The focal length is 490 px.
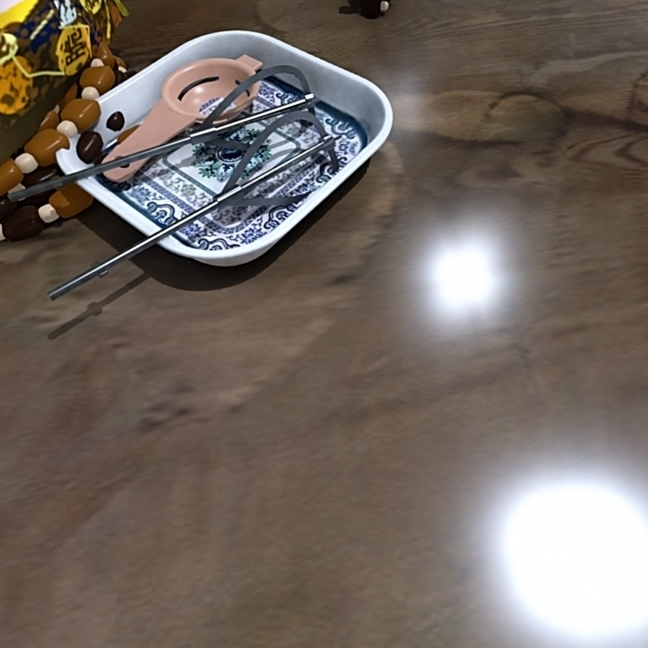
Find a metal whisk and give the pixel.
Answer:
[237, 193]

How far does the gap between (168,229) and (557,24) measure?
30.6 cm

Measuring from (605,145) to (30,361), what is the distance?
316 mm

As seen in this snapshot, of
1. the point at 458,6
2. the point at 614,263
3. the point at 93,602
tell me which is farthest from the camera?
the point at 458,6

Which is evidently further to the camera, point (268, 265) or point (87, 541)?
point (268, 265)

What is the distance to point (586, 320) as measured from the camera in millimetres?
218

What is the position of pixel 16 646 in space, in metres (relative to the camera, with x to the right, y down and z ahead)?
(-0.103, 0.108, 0.166)

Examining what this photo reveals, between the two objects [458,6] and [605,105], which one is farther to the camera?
[458,6]

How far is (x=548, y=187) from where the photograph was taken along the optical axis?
0.848ft

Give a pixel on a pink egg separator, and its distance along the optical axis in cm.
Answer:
[169, 124], 26.8 cm

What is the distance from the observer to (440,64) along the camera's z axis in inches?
12.47

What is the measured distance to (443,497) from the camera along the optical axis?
18.3 cm

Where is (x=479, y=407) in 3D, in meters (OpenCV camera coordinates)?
(0.063, 0.034, 0.200)

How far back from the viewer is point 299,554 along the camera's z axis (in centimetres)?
17.6

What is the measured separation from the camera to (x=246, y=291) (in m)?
0.234

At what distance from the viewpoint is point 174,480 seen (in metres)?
0.191

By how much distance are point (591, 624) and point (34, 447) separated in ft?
0.703

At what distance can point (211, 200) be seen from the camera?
0.257m

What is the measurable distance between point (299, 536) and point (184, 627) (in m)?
0.047
